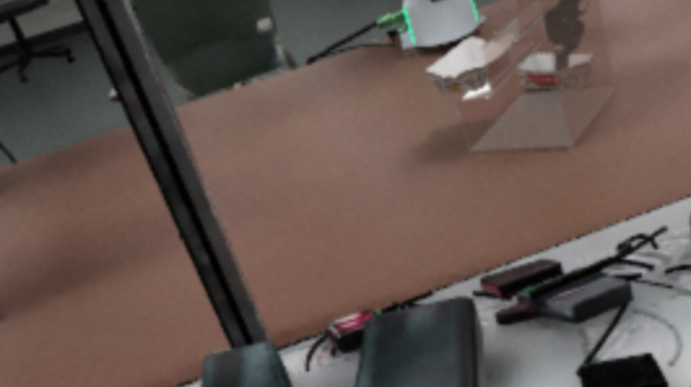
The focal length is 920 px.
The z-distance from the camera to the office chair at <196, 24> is 3.08 m.
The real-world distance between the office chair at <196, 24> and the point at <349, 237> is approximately 1.97 m.
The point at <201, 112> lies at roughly 2.05 m from the camera.
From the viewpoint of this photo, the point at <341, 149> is 1.58 m away.
